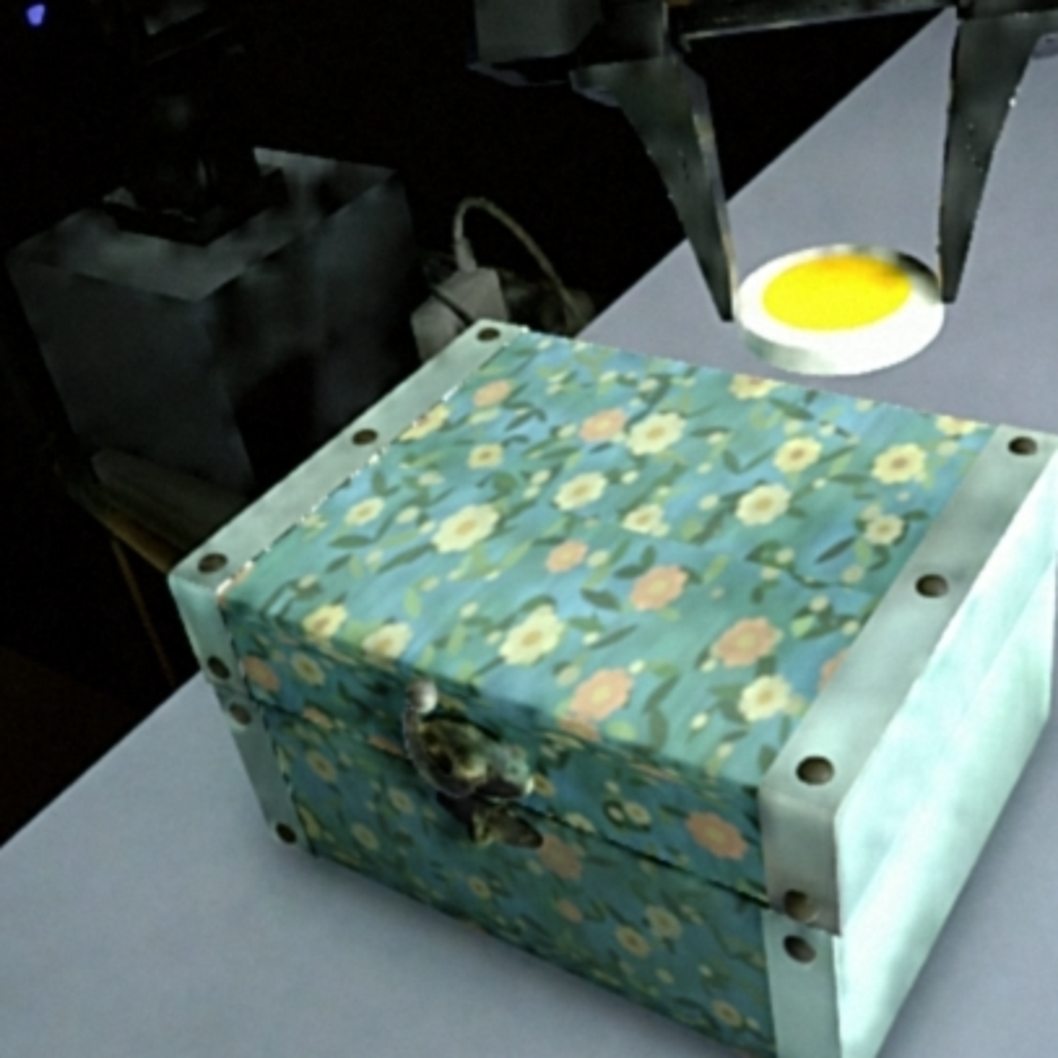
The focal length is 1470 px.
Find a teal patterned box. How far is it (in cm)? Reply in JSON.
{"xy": [692, 622], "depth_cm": 28.9}
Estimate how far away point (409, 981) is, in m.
0.336
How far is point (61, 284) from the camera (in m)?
0.698
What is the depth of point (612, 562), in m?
0.309
